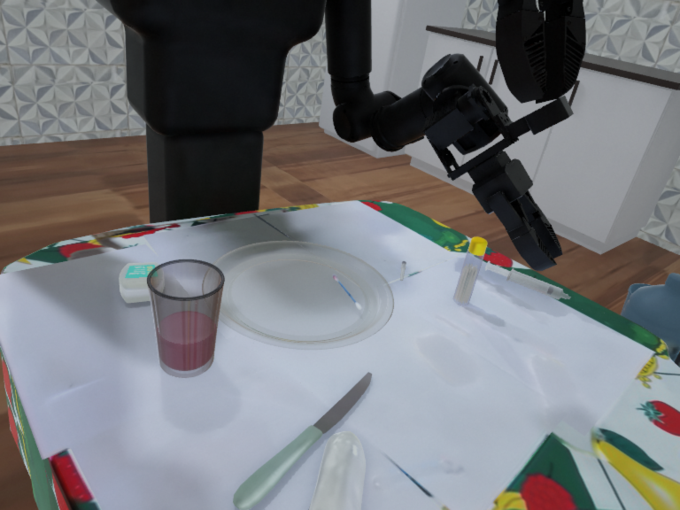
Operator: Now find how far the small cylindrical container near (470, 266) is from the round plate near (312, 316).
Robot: around 0.215 m
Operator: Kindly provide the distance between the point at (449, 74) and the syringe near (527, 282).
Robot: around 0.322 m
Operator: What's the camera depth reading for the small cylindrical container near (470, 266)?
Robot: around 0.656 m
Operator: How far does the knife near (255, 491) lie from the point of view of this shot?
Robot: around 0.393 m
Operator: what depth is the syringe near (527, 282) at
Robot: around 0.746 m
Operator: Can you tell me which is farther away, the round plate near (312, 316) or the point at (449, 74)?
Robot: the point at (449, 74)
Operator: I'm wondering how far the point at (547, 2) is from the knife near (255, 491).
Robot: around 0.447 m
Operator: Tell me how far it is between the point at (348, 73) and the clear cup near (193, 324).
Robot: around 0.643 m
